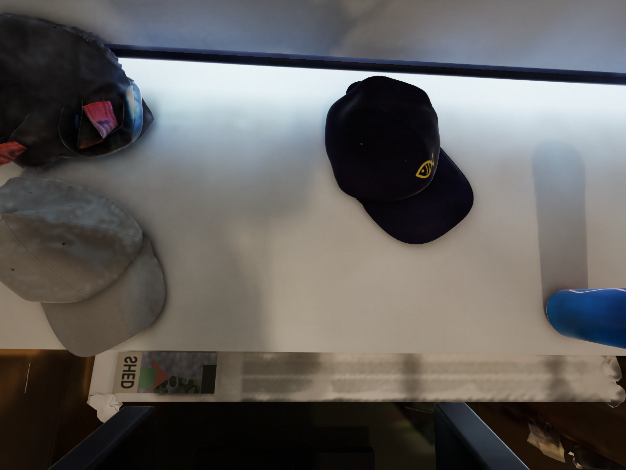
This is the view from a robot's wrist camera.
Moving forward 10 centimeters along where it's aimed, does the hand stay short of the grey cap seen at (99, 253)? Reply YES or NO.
YES

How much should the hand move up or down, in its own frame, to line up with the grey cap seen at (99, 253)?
up 4.2 centimeters

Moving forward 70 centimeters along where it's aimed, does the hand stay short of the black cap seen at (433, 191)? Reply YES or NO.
NO

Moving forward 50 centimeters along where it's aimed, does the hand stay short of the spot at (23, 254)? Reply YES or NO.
NO

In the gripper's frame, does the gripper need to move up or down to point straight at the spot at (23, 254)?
up

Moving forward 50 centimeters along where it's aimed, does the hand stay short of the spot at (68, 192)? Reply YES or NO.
NO

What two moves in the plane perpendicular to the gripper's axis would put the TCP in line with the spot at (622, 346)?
right 36.4 centimeters / down 6.6 centimeters

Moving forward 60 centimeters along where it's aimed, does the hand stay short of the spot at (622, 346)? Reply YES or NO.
NO

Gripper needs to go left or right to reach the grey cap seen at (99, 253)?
left

